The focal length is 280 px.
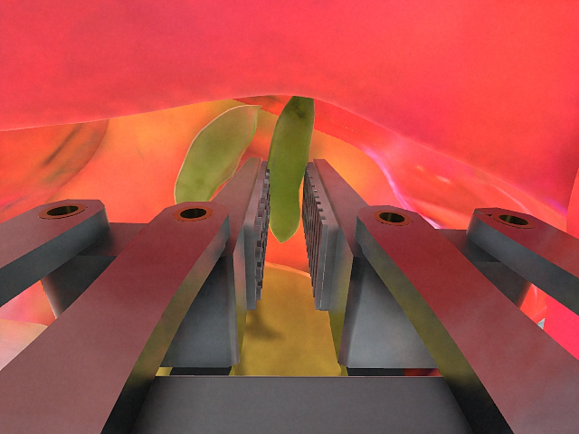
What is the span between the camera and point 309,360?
0.111 m

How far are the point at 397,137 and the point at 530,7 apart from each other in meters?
0.098

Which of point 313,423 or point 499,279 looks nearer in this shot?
point 313,423

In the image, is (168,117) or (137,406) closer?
(137,406)

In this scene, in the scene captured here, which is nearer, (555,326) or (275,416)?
(275,416)

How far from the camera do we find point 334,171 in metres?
0.088

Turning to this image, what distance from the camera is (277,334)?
11.3 cm

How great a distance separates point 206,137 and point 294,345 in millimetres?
99

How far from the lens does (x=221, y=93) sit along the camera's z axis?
0.206 ft

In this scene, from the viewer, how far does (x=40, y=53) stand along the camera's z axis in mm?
44

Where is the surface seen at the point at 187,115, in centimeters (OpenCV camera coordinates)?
(-4.9, -4.9, 13.5)

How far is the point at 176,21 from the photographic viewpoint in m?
0.041

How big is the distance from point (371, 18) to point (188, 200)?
12.3cm

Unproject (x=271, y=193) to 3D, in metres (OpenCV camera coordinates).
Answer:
(-0.007, -0.009, 0.104)

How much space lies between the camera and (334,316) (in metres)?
0.057

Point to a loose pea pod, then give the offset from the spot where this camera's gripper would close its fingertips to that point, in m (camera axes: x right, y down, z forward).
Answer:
(294, 117), offset (0.003, -0.021, -0.018)

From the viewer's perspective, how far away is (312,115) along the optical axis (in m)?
0.088
